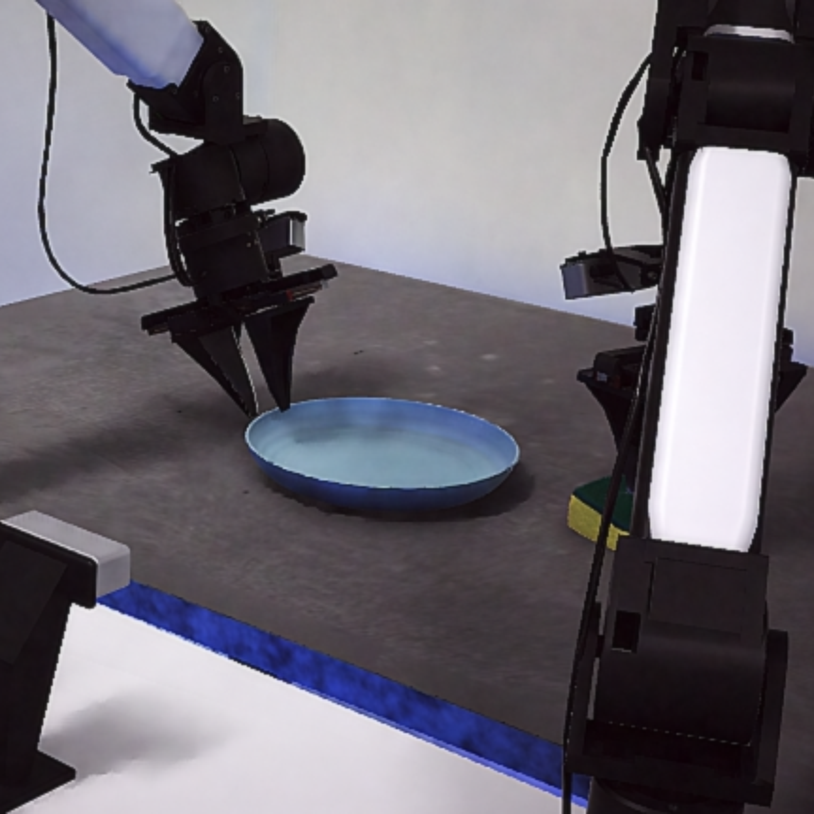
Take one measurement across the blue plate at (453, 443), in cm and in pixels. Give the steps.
Physical size ≈ 19.8 cm
Opposite edges: (252, 455), (519, 455)
Apparent size = 519 − 252 = 267 px
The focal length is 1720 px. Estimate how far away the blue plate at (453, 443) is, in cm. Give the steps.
Depth = focal length × physical size ÷ apparent size = 1720 × 19.8 ÷ 267 = 127.6 cm
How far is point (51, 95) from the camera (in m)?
1.21
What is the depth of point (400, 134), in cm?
179.1
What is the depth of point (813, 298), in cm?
155.3
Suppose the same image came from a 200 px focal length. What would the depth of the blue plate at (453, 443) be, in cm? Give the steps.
Depth = focal length × physical size ÷ apparent size = 200 × 19.8 ÷ 267 = 14.8 cm
